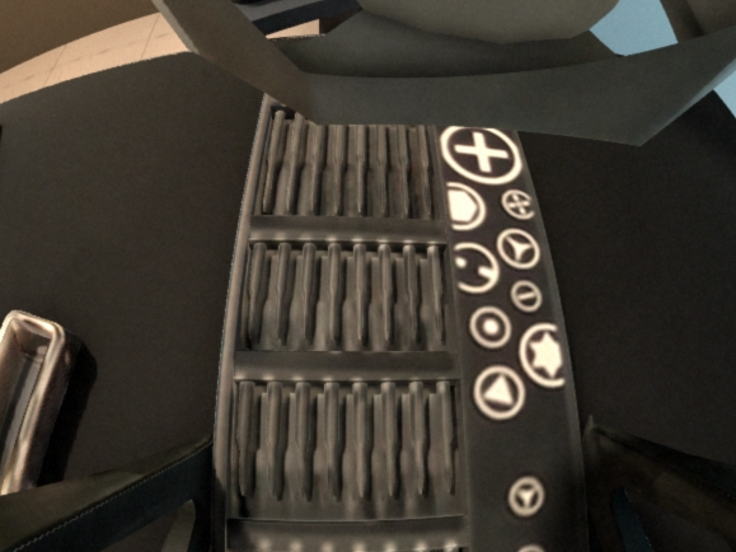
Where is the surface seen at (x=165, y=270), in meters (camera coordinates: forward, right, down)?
(0.139, -0.069, -0.003)

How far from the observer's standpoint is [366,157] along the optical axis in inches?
5.51

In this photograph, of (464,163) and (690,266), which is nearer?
(464,163)

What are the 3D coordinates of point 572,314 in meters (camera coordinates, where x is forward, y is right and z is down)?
(0.141, 0.071, 0.013)

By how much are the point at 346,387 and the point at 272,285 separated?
1.32 inches

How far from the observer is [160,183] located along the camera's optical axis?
15.6cm

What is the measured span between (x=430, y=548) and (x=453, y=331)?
0.179 feet

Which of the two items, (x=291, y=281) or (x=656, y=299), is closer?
(x=291, y=281)

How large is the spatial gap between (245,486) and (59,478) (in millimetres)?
71

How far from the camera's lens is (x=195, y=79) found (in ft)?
0.61

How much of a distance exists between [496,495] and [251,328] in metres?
0.07

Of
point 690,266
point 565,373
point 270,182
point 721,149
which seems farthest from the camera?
point 721,149

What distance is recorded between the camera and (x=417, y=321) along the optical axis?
0.12m

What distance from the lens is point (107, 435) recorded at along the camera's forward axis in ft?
0.37

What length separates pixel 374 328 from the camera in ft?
0.37

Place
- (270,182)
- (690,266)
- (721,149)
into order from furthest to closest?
(721,149), (690,266), (270,182)

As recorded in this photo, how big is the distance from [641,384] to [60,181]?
0.24 m

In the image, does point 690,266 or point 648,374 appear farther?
point 690,266

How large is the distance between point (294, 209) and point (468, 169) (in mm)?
55

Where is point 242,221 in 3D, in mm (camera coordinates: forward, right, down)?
(117, -35, -15)

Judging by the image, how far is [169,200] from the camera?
0.501 ft

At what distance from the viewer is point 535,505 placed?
0.293 feet

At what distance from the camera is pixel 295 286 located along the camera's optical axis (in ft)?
0.38
